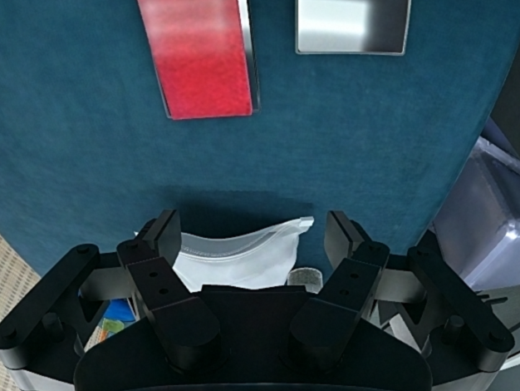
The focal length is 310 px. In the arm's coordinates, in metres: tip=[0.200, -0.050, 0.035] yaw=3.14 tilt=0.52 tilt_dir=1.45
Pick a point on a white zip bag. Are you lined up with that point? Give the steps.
White zip bag: pixel (223, 275)
Going straight down, the gripper lands at: (263, 101)
Gap right in the picture ~ -0.032 m
Gap up in the picture ~ -0.147 m
Picture right, in the arm's axes = (cos(yaw), sin(yaw)) = (cos(3.14), sin(3.14)) = (-1.000, 0.002)
Picture up, in the arm's axes = (-sin(yaw), cos(yaw)) = (-0.002, -1.000)
Move = gap right * picture right + gap up * picture up = -0.032 * (-1.000, 0.002) + (-0.147) * (-0.002, -1.000) = (0.032, 0.147) m
New position = tip + move = (0.200, -0.050) + (0.032, 0.147) = (0.232, 0.097) m
Length of the move = sqrt(0.032**2 + 0.147**2) = 0.150 m
Lined up (within 0.02 m)? 0.150 >= 0.02, so no
